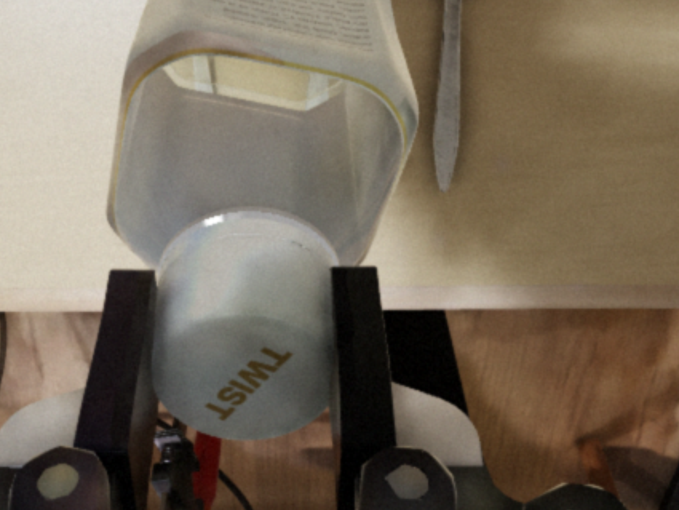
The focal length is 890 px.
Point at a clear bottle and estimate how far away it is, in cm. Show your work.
Pixel: (309, 63)
Edges: (121, 87), (413, 87)
Size in the image = 413 - 121 = 292 px
Real size ≈ 5.6 cm
Depth = focal length × real size / size in the image = 890 × 5.6 / 292 = 17.1 cm
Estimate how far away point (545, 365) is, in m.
1.561
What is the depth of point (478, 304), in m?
0.470
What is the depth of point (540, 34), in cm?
37.5
